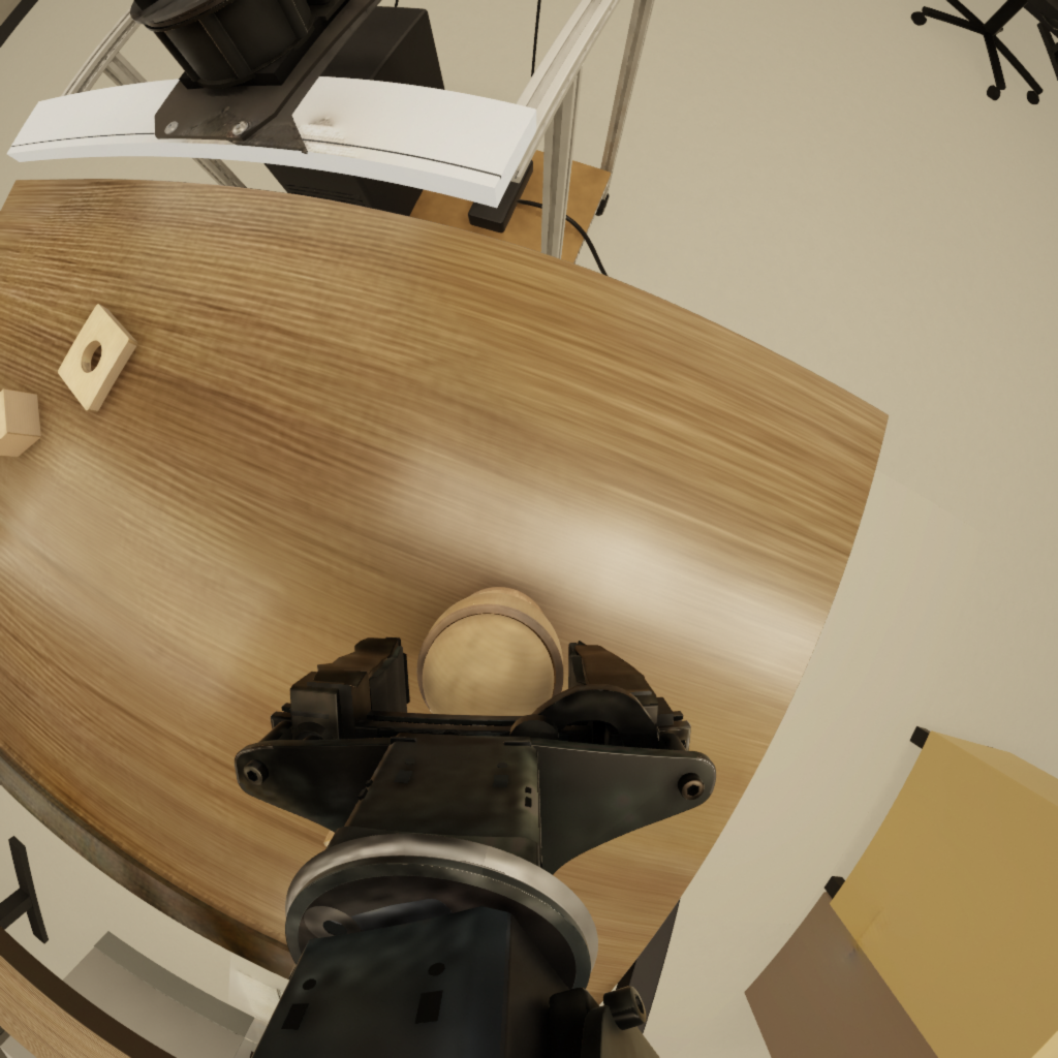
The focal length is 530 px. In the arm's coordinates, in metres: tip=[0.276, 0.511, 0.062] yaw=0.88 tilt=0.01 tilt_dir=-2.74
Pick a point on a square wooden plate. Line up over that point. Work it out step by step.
Square wooden plate: pixel (118, 355)
Where the gripper would land: (492, 657)
Error right in the image ≈ -0.203 m
Error up in the image ≈ 0.134 m
Image right, in the arm's axes = (cos(yaw), sin(yaw)) = (cos(0.88), sin(0.88)) = (0.637, 0.771)
Image up, in the arm's axes = (-sin(yaw), cos(yaw)) = (-0.771, 0.637)
Move = error right × image right + error up × image up = -0.203 × (0.637, 0.771) + 0.134 × (-0.771, 0.637) = (-0.233, -0.071) m
New position = tip + move = (0.276, 0.511) + (-0.233, -0.071) = (0.043, 0.440) m
Length of the move = √((-0.233)² + (-0.071)²) = 0.244 m
Lined up to begin with (within 0.02 m)? 0.244 ≥ 0.02, so no
